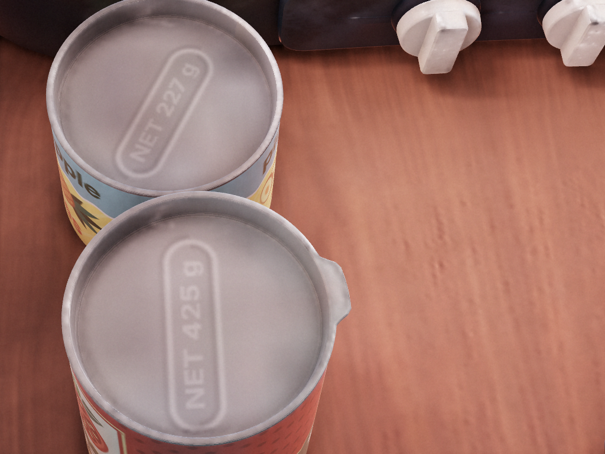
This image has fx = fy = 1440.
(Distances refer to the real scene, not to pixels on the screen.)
From point x=436, y=258 to point x=258, y=62 it is 8.5 centimeters.
As the crow flies, point x=25, y=38 to point x=218, y=133 is 9.4 centimeters.
The z-distance from the camera to point x=534, y=429 is 42.4 centimeters.
In camera coordinates, point x=436, y=258 has a depth of 44.6 centimeters.
